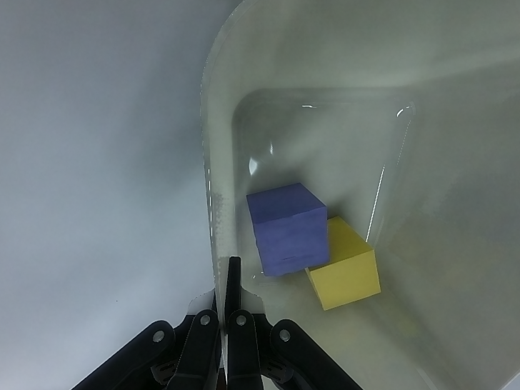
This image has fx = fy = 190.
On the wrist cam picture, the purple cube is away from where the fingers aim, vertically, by 2.3 cm up.
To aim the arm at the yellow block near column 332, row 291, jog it 9.5 cm to the right and 6.1 cm down.
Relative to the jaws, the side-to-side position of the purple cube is 4.1 cm to the right.
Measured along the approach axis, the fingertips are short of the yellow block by 3.1 cm.
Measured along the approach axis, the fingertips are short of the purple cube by 3.7 cm.
